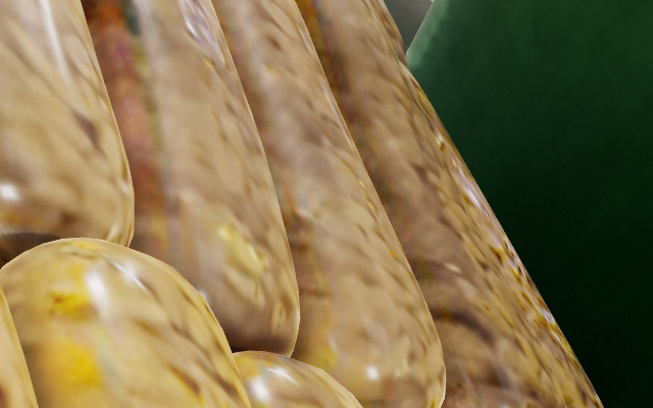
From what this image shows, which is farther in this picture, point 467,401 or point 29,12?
point 467,401

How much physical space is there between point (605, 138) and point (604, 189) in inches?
0.68

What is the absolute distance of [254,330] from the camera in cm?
22.4

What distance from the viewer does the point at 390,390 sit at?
251 mm

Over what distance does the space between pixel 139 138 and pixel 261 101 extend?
0.188ft

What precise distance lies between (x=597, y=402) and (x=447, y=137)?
0.301 ft

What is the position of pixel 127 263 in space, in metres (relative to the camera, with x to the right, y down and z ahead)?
(-0.027, 0.008, 0.175)

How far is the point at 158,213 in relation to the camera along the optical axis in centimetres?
21.9

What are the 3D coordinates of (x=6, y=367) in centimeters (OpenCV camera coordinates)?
(-3.6, 1.8, 14.7)

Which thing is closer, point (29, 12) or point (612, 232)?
point (29, 12)

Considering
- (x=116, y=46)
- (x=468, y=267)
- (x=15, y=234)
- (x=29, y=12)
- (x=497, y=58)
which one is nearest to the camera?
(x=15, y=234)

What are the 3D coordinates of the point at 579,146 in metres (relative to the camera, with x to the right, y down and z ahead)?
(0.086, -0.020, 0.446)

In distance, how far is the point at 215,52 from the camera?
260 millimetres

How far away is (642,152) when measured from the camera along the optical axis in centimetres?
42.7

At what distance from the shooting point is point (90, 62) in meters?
0.222

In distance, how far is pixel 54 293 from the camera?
166mm

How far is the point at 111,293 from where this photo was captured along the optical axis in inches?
6.60

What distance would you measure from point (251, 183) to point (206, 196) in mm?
17

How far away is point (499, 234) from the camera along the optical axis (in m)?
0.366

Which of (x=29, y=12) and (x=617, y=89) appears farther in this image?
(x=617, y=89)

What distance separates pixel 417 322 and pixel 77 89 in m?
0.091

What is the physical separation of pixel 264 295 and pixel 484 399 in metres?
0.076

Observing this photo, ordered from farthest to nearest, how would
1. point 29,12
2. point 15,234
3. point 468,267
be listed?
point 468,267 > point 29,12 > point 15,234
